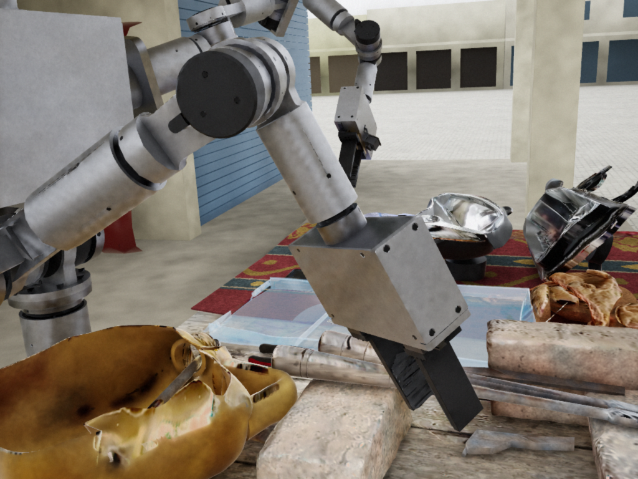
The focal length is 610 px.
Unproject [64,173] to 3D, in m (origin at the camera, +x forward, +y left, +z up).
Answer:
(0.437, 0.183, 0.048)

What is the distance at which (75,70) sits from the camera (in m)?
0.870

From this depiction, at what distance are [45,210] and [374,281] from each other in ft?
0.797

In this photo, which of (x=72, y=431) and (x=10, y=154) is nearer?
(x=72, y=431)

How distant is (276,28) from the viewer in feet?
4.714

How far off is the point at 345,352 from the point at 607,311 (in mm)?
434

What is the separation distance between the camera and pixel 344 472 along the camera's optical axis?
529 mm

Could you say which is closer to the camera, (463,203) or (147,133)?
(147,133)

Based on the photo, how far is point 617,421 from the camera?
1.892ft

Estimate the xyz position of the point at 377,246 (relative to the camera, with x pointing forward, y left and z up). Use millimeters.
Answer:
(397, -38, -5)

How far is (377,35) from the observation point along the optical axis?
4.039ft

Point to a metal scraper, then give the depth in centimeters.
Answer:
[488,443], 64.8 centimeters

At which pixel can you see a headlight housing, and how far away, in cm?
(554, 231), 122.6 cm

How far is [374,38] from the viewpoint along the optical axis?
4.033 feet

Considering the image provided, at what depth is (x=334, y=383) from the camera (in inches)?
26.49

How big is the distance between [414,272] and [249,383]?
0.338 meters

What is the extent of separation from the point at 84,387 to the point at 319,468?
34.3 cm

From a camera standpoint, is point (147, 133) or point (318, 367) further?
point (318, 367)

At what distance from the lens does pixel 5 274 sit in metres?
0.493
